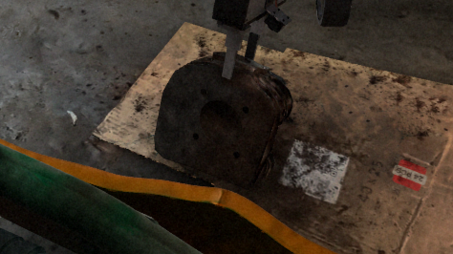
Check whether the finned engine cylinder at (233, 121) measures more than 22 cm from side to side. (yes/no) No
